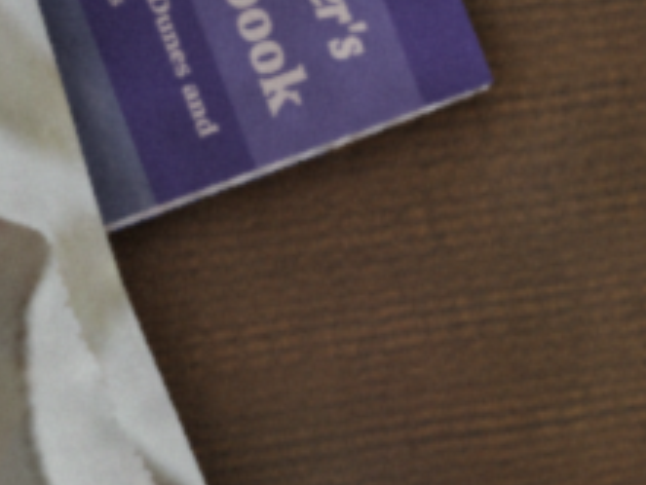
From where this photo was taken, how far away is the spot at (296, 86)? ~381 millimetres
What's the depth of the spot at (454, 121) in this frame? ~392 millimetres
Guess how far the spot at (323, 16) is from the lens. ~384 millimetres
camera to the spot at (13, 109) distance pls ~336 millimetres
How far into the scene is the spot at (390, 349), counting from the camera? ~383 millimetres
